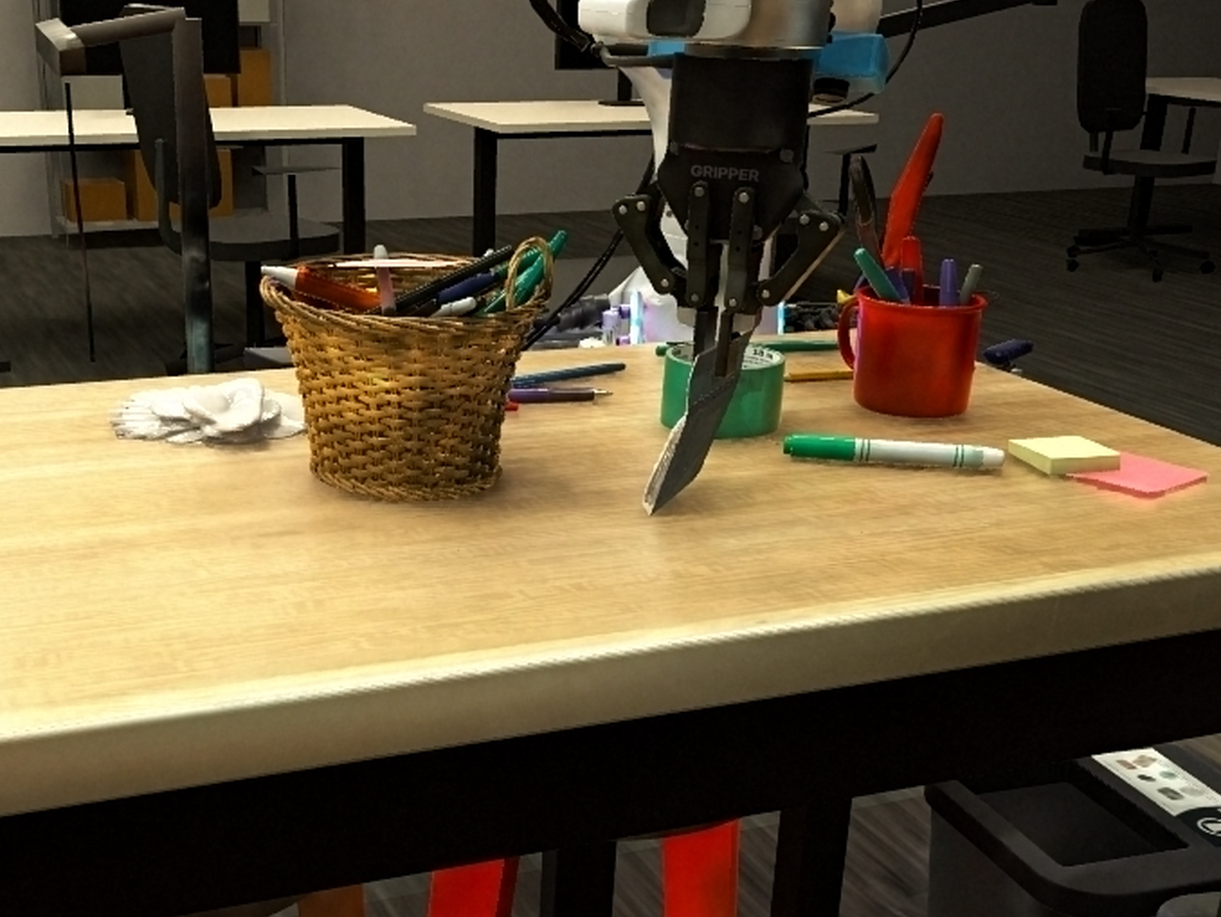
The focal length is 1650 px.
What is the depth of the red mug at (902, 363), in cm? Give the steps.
Real size ≈ 7.9 cm
Endpoints: (894, 416), (913, 306)
Size in the image = √((913 - 894)² + (416 - 306)²) = 112 px
Depth = focal length × real size / size in the image = 1650 × 7.9 / 112 = 116.4 cm
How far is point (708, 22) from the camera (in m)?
0.834
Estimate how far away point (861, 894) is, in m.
2.423
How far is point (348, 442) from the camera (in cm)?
96.9
